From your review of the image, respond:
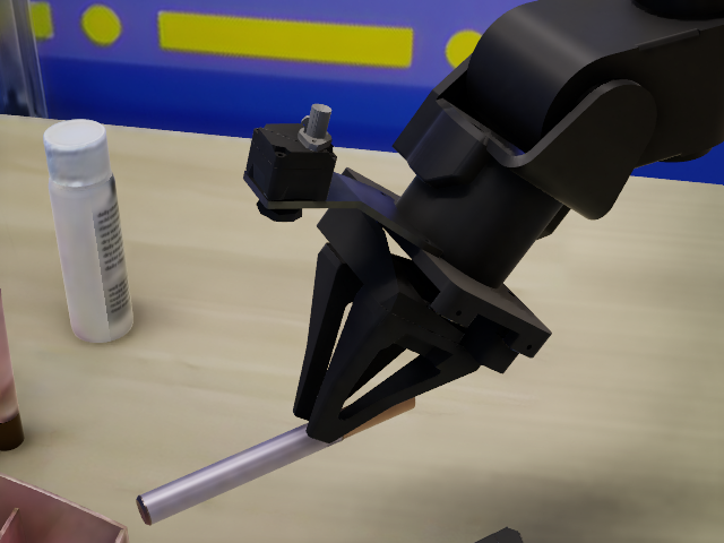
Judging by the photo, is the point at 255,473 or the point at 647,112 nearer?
the point at 647,112

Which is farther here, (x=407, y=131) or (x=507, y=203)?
(x=407, y=131)

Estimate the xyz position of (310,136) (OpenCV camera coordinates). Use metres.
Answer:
(-0.019, -0.050, 0.426)

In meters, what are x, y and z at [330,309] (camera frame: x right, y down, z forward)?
(-0.013, 0.016, 0.494)

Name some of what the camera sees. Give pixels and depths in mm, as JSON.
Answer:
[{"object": "white bottle", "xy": [88, 281], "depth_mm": 707}, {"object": "silver cylinder", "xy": [147, 502], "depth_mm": 483}]

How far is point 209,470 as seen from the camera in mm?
496

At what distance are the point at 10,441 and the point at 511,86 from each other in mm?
362

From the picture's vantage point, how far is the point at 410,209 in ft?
1.555

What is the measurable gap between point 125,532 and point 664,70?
32.3 cm

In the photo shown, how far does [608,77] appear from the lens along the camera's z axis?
1.456 feet

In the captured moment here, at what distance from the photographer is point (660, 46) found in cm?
44.7

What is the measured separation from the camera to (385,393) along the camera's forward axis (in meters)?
0.504

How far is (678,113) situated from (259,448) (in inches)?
8.91

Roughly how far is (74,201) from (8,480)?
192mm

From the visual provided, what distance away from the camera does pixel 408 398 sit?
50.7cm

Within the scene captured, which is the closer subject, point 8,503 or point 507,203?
point 507,203

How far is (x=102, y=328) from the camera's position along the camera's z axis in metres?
0.728

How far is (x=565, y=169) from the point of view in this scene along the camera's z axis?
1.468 ft
